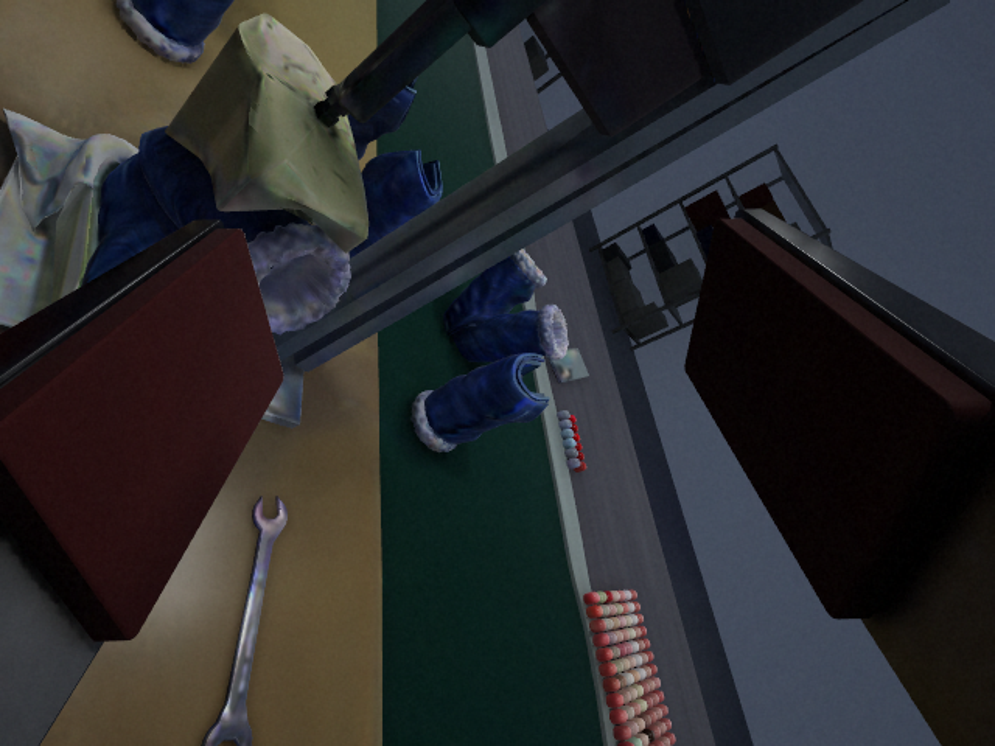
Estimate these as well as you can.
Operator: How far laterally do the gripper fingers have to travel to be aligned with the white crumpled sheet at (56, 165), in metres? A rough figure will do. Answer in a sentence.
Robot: The lateral shift required before the jaws line up with the white crumpled sheet at (56, 165) is 0.27 m left.
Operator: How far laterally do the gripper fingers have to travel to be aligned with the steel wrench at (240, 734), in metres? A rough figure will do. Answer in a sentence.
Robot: The lateral shift required before the jaws line up with the steel wrench at (240, 734) is 0.15 m left.
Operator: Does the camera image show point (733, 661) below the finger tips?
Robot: Yes.
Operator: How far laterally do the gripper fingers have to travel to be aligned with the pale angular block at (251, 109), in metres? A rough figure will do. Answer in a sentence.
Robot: The lateral shift required before the jaws line up with the pale angular block at (251, 109) is 0.11 m left.
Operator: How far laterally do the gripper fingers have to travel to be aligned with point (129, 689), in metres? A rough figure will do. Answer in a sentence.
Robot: The lateral shift required before the jaws line up with point (129, 689) is 0.20 m left.
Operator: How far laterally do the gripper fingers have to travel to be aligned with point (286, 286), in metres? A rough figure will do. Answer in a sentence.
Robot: The lateral shift required before the jaws line up with point (286, 286) is 0.12 m left.
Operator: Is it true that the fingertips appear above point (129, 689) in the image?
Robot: Yes.
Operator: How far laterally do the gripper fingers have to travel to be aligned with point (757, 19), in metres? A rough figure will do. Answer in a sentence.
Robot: The lateral shift required before the jaws line up with point (757, 19) is 0.13 m right.
